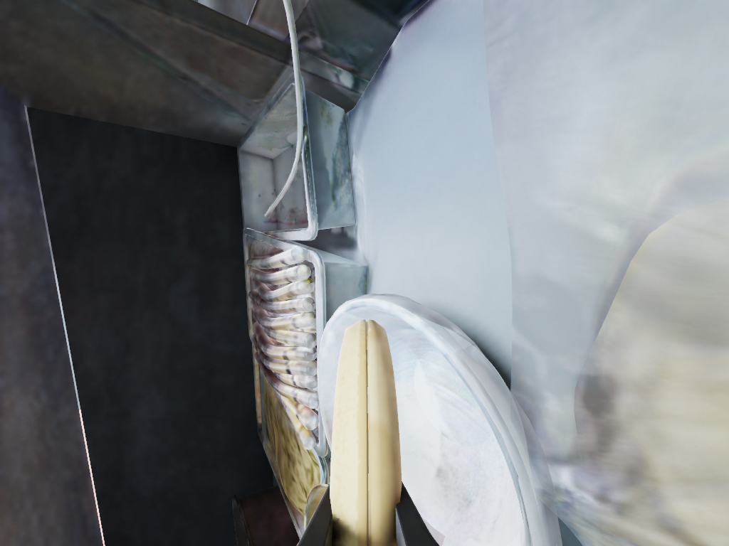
Question: What distance is the long white strip at x=287, y=4 from the camera at? A rough figure will do. Reply in plain English.
Answer: The long white strip at x=287, y=4 sits 17 cm from the camera.

Question: Given the surface at x=504, y=308 and the surface at x=126, y=41, return the one closer to the camera. Reply in plain English.
Answer: Comparing the surface at x=504, y=308 and the surface at x=126, y=41, the smaller distance from the camera belongs to the surface at x=504, y=308.

Question: between the surface at x=98, y=57 and the surface at x=420, y=189 which is further from camera
Reply in plain English.
Answer: Between the surface at x=98, y=57 and the surface at x=420, y=189, the object deeper in the scene is the surface at x=98, y=57.

Question: Who's closer to the camera, the surface at x=313, y=188 or the surface at x=251, y=522? Reply in plain English.
Answer: In the comparison between the surface at x=313, y=188 and the surface at x=251, y=522, the closer to the camera is the surface at x=313, y=188.

Question: The long white strip at x=287, y=4 to the surface at x=251, y=522, how far? A rough figure will do. Reply in plain English.
Answer: As the crow flies, the long white strip at x=287, y=4 to the surface at x=251, y=522 is 61 cm.

Question: Need depth of the surface at x=235, y=247 from the camera. A rough figure will do. Reply in plain English.
Answer: The camera is separated from the surface at x=235, y=247 by 53 cm.

Question: Please determine how far apart the surface at x=313, y=188 and the surface at x=235, y=247 are. A rough figure will do. Reply in plain English.
Answer: A straight line from the surface at x=313, y=188 to the surface at x=235, y=247 would be 38 cm long.

